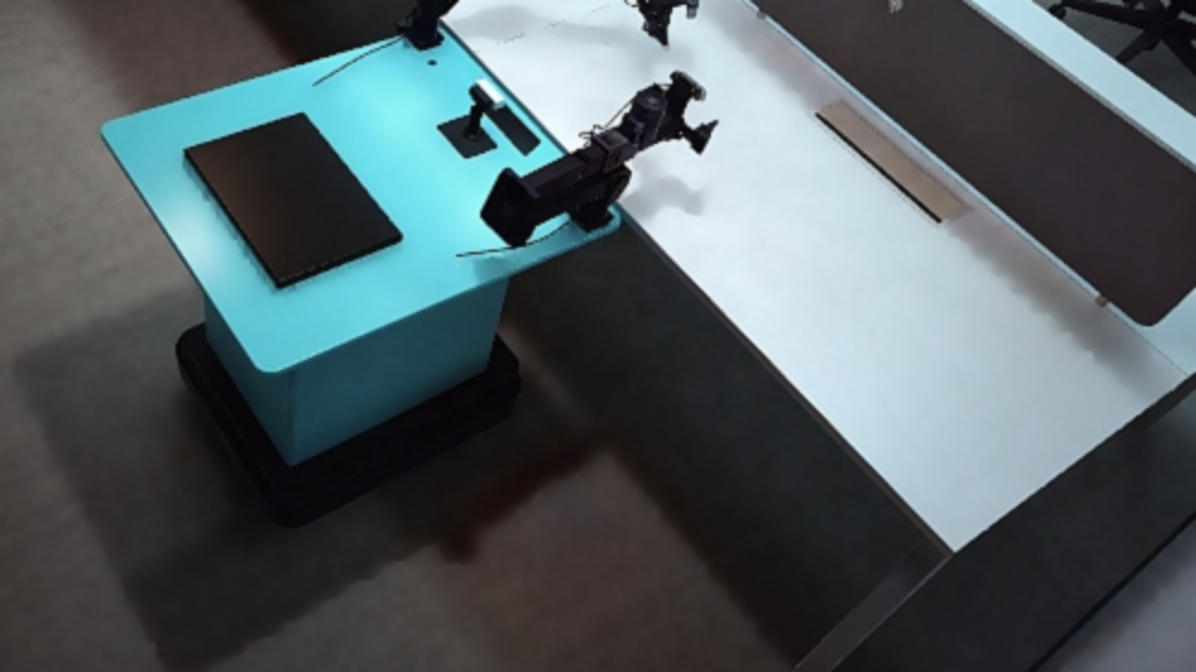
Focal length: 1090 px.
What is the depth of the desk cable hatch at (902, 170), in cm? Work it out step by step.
True size ≈ 35.8 cm
Endpoints: (830, 108), (953, 213)
Size in the image = √((953 - 830)² + (213 - 108)²) = 162 px
Depth = focal length × true size / size in the image = 1090 × 35.8 / 162 = 240.9 cm
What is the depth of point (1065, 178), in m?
2.101
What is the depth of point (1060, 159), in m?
2.093
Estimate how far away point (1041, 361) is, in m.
2.044
